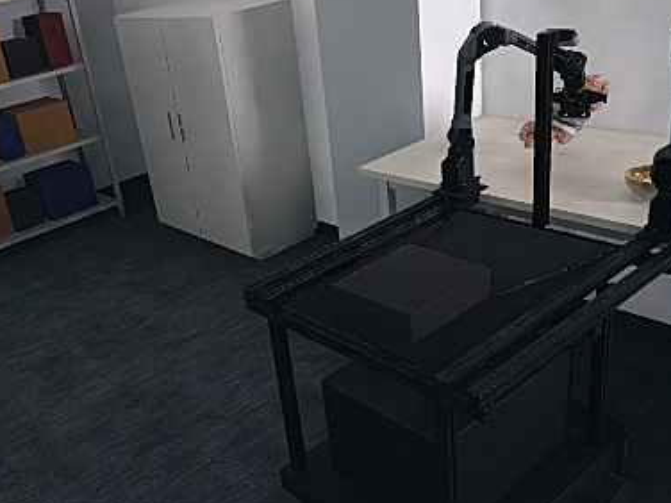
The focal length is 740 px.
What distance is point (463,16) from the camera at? 2.78 meters
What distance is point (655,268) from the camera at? 1.67 meters
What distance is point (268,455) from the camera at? 2.37 meters
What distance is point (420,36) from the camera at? 2.64 meters
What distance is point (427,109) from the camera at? 2.76 meters
